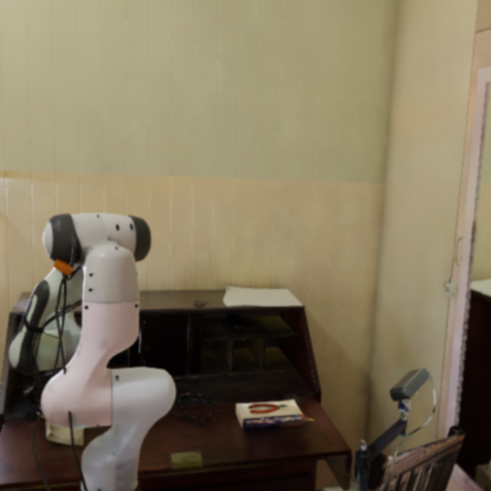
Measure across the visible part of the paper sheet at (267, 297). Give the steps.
Actual span ≈ 28.3 cm
Edge pixels: (225, 295), (298, 300)
Apparent span = √((298 − 225)² + (300 − 295)²) = 73 px
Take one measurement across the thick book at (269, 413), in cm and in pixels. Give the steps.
Actual span ≈ 19.9 cm
Edge pixels: (237, 417), (301, 411)
Apparent span = √((301 − 237)² + (417 − 411)²) = 64 px
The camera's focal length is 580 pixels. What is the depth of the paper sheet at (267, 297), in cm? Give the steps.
Distance from the camera = focal length × actual span / apparent span = 580 × 28.3 / 73 = 224.8 cm
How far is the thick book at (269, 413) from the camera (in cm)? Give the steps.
Distance from the camera = focal length × actual span / apparent span = 580 × 19.9 / 64 = 180.3 cm
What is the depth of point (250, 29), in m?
2.214
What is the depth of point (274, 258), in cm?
240.0
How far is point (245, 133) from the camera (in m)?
2.276
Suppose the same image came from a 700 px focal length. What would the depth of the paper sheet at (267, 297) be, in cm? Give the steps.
Distance from the camera = focal length × actual span / apparent span = 700 × 28.3 / 73 = 271.4 cm
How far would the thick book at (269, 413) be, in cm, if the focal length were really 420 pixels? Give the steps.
Distance from the camera = focal length × actual span / apparent span = 420 × 19.9 / 64 = 130.6 cm
